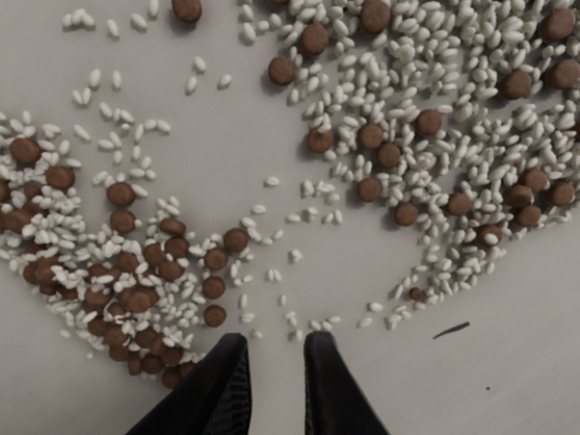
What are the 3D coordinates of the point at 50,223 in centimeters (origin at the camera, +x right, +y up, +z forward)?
(-7.5, -0.2, 9.9)

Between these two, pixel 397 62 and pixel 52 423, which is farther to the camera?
pixel 52 423

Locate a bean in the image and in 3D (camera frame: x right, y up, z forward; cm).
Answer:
[125, 222], at (-5.1, -0.2, 9.7)

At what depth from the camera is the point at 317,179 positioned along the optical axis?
9.5 centimetres

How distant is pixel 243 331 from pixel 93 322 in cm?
5.1

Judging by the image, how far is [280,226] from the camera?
99 millimetres

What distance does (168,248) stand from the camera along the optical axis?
9.8 centimetres

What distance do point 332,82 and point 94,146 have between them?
7.5 centimetres

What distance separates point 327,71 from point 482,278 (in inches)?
3.32

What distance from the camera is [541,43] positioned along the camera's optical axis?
0.080m

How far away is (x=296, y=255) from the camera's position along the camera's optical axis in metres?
0.099

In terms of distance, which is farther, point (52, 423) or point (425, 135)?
point (52, 423)

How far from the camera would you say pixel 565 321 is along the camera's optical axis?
0.330ft

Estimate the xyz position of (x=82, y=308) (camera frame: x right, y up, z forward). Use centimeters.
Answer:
(-7.3, -3.3, 11.0)

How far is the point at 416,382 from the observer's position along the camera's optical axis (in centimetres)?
11.0

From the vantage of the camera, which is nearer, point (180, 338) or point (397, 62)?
point (397, 62)

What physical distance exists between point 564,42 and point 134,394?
18.5cm

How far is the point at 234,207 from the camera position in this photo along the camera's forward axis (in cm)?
9.8
